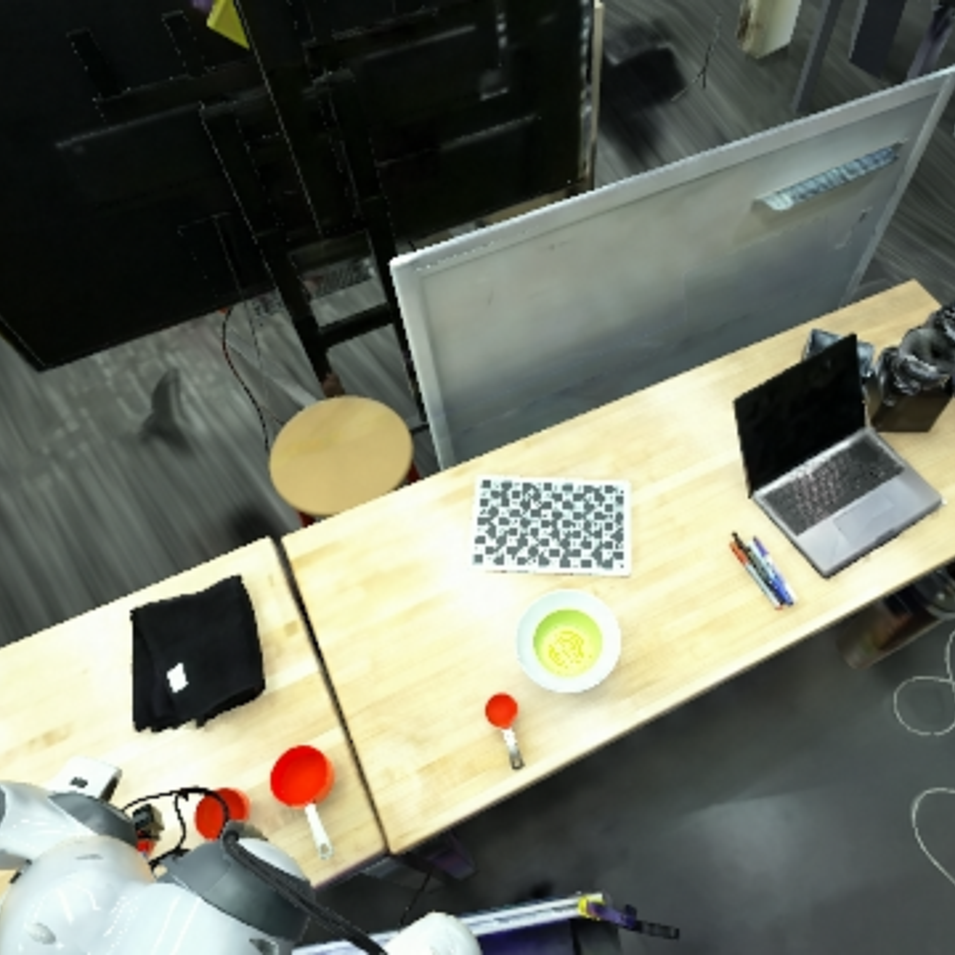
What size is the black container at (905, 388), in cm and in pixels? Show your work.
Physical size ≈ 20.8 cm
Edges: (912, 332), (912, 432)
Size in the image = 432 - 332 = 100 px
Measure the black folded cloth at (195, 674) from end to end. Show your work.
Physical size ≈ 22.4 cm
Edges: (186, 594), (202, 726)
Size in the image = √((202 - 186)² + (726 - 594)²) = 133 px
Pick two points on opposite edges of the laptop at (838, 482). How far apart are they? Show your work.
Physical size ≈ 37.5 cm
Edges: (778, 374), (875, 548)
Size in the image = √((875 - 778)² + (548 - 374)²) = 199 px
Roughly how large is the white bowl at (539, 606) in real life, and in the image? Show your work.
Physical size ≈ 17.6 cm
Edges: (514, 640), (620, 640)
Size in the image = 620 - 514 = 106 px
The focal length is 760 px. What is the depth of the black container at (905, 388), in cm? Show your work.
Distance = focal length · physical size / size in the image = 760 · 20.8 / 100 = 158.1 cm
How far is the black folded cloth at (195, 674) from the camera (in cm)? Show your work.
Distance = focal length · physical size / size in the image = 760 · 22.4 / 133 = 128.0 cm
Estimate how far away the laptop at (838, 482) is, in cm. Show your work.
Distance = focal length · physical size / size in the image = 760 · 37.5 / 199 = 143.2 cm
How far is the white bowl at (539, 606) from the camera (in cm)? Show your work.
Distance = focal length · physical size / size in the image = 760 · 17.6 / 106 = 126.2 cm
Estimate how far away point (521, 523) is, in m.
1.44
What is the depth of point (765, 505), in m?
1.46
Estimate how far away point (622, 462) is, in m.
1.52
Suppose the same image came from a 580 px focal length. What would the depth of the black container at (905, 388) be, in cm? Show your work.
Distance = focal length · physical size / size in the image = 580 · 20.8 / 100 = 120.6 cm
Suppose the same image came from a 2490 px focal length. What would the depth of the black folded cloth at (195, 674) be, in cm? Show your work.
Distance = focal length · physical size / size in the image = 2490 · 22.4 / 133 = 419.4 cm
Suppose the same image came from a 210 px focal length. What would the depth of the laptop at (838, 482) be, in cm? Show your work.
Distance = focal length · physical size / size in the image = 210 · 37.5 / 199 = 39.6 cm
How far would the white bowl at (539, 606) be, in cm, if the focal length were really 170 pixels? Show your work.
Distance = focal length · physical size / size in the image = 170 · 17.6 / 106 = 28.2 cm
